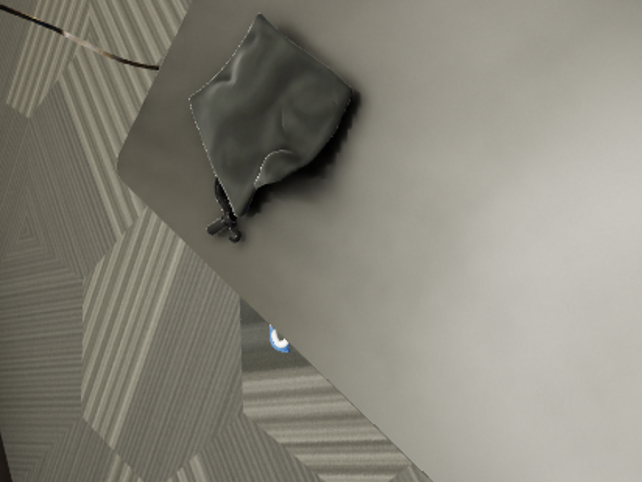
depth excess of the spot at pixel (165,289) over the spot at pixel (267,164) ... 1487 mm.
distance the spot at pixel (616,251) to the black drawstring bag @ (276,133) ... 234 mm.
the spot at pixel (257,359) ↔ the spot at pixel (165,289) distance ... 385 mm.
